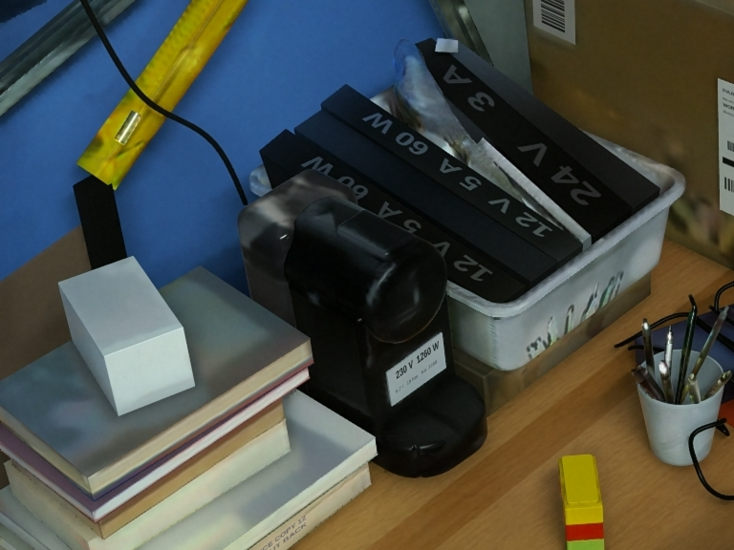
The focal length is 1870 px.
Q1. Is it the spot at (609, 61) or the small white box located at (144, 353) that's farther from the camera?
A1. The spot at (609, 61).

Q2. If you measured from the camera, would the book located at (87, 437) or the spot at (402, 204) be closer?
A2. The book located at (87, 437).

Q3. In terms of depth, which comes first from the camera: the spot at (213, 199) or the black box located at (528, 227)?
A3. The black box located at (528, 227).

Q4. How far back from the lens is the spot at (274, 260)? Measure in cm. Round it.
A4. 167cm.

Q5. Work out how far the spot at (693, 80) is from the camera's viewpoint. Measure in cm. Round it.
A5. 179cm.

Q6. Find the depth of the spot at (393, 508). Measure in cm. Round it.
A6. 168cm.

